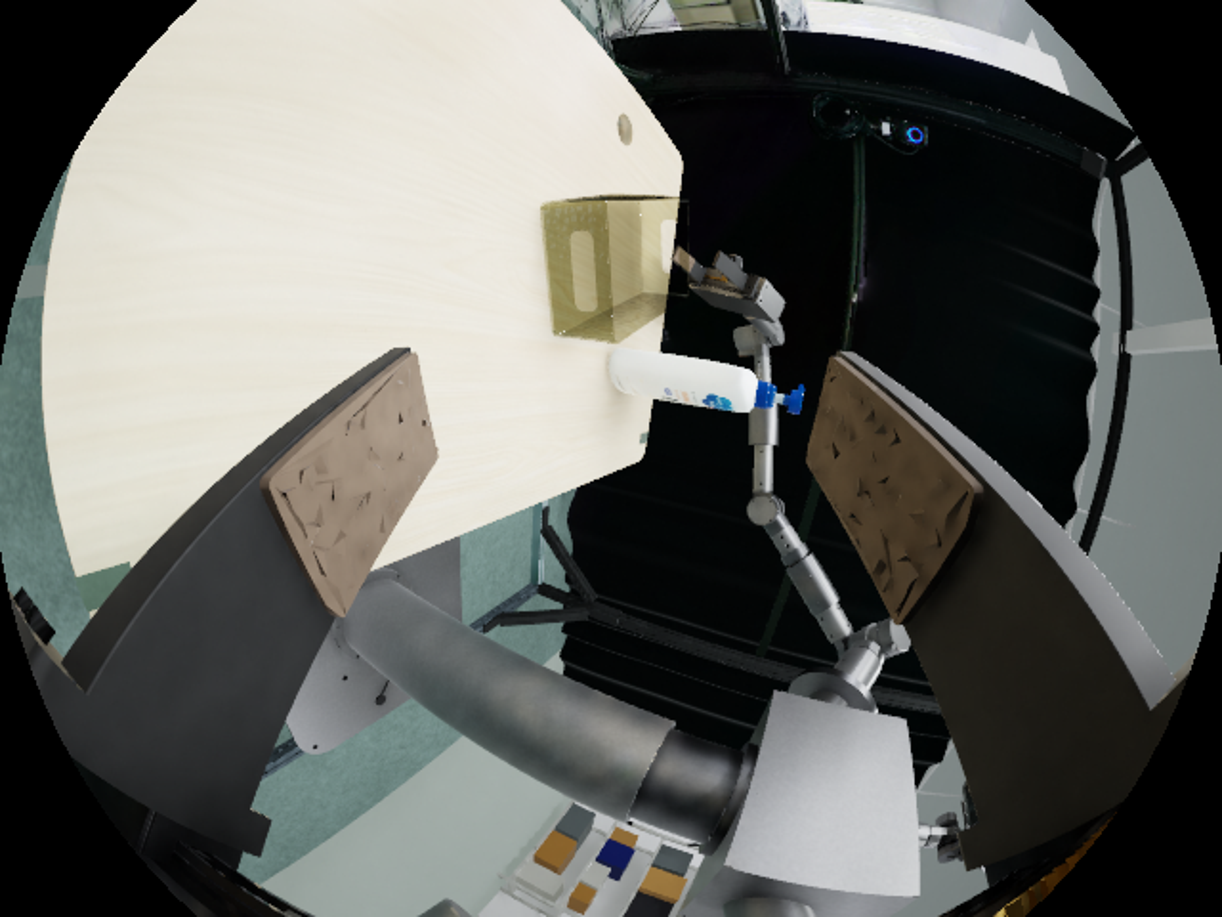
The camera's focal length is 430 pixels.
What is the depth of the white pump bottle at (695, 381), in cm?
58.3
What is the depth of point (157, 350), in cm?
12.3
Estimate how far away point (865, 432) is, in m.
0.061
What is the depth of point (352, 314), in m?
0.235
